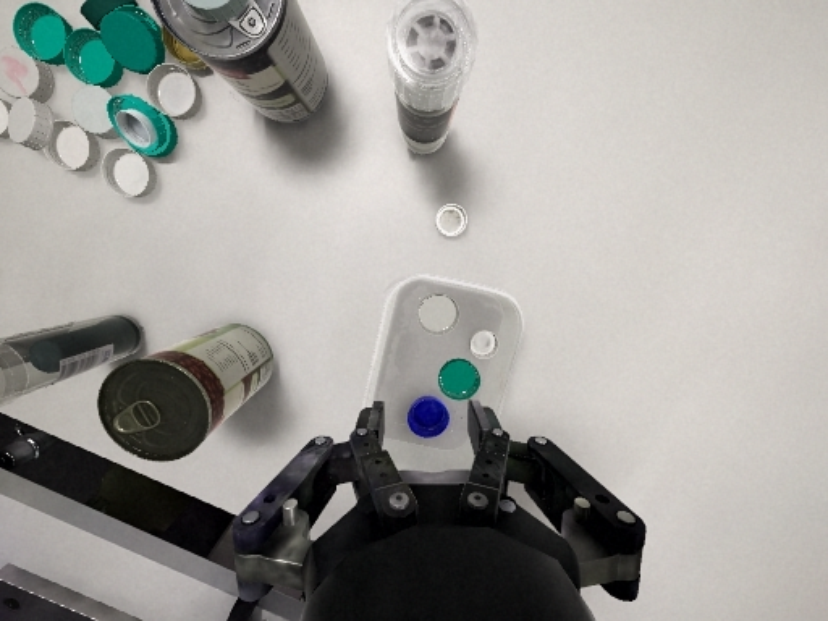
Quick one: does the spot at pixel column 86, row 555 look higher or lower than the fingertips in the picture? Lower
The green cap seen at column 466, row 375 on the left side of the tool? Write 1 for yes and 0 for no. 0
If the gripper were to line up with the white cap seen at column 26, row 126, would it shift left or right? Left
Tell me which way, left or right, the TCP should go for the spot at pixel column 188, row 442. Left
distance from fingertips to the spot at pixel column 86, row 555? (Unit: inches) Roughly 17.0 in
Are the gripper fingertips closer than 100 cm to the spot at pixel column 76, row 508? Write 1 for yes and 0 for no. 1
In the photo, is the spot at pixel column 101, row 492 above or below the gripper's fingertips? Below
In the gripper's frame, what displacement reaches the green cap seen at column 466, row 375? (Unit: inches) 1.8 in right, 0.9 in down and 4.8 in forward
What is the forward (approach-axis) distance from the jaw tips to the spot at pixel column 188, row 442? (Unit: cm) Roughly 1.8 cm
